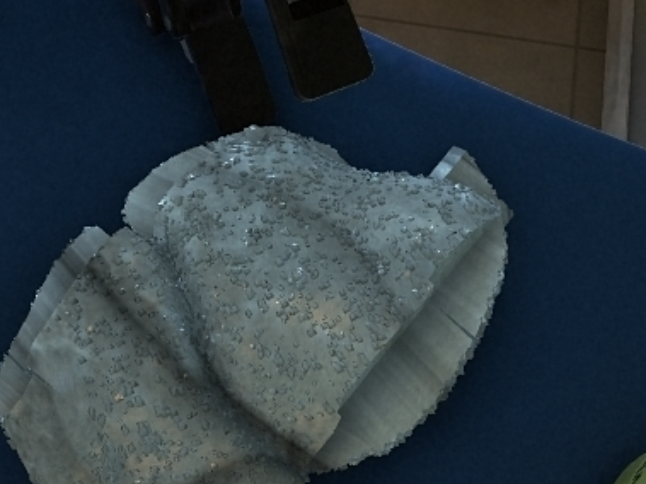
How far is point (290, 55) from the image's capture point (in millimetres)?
279

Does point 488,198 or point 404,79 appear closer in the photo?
point 488,198

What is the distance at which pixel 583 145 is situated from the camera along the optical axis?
0.36 meters

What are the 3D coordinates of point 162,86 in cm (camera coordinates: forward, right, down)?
(36.3, -5.9, -5.8)

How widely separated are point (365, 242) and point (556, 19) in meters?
1.24

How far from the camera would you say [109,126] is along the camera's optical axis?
1.168 ft

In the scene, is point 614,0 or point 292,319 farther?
point 614,0

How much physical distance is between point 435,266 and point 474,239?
0.075 feet

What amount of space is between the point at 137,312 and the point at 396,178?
91 mm

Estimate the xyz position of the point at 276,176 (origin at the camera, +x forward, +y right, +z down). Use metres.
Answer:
(0.292, -0.014, -0.019)

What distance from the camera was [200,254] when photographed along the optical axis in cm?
27.4

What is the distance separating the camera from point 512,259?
13.49 inches

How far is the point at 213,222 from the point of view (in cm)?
27.9

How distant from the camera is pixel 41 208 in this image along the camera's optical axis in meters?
0.34

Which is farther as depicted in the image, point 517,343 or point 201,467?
point 517,343

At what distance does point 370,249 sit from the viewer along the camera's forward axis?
28.4 cm

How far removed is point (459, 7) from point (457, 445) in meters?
1.20

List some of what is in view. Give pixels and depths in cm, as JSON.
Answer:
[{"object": "crumpled grey cloth", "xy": [299, 326], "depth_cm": 26.9}]
